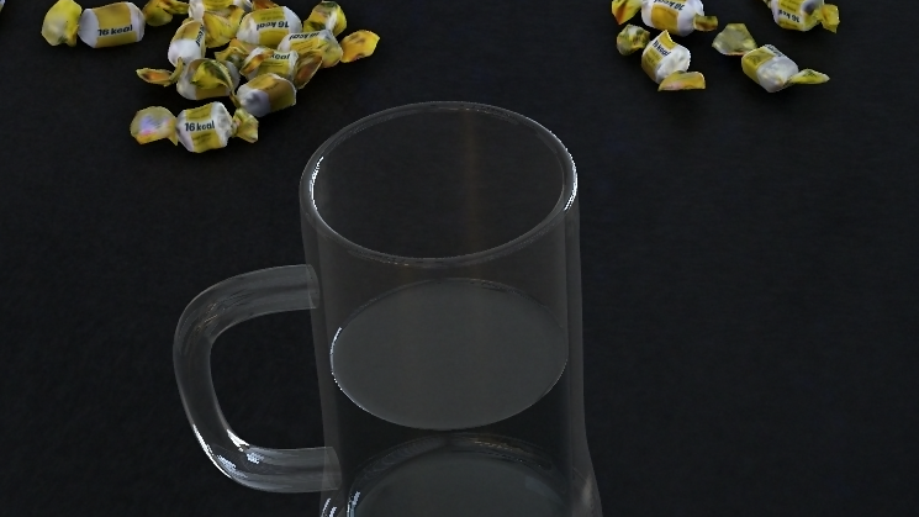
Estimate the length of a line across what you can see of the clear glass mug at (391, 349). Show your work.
Real size ≈ 12.9 cm
Edges: (174, 366), (582, 335)
Size in pixels = √((582 - 174)² + (366 - 335)²) = 409 px
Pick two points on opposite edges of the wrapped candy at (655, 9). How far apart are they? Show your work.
Real size ≈ 4.5 cm
Edges: (613, 1), (717, 21)
Size in pixels = √((717 - 613)² + (21 - 1)²) = 106 px
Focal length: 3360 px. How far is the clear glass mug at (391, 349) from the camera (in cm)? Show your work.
Distance from the camera = focal length · real size / size in pixels = 3360 · 12.9 / 409 = 106.0 cm
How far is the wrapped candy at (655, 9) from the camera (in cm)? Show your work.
Distance from the camera = focal length · real size / size in pixels = 3360 · 4.5 / 106 = 142.6 cm
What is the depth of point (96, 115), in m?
1.361
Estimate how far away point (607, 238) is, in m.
1.269
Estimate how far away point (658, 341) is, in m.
1.218
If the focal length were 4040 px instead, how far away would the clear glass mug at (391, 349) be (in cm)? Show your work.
Distance from the camera = focal length · real size / size in pixels = 4040 · 12.9 / 409 = 127.4 cm
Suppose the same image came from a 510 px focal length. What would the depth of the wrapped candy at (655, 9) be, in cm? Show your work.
Distance from the camera = focal length · real size / size in pixels = 510 · 4.5 / 106 = 21.7 cm
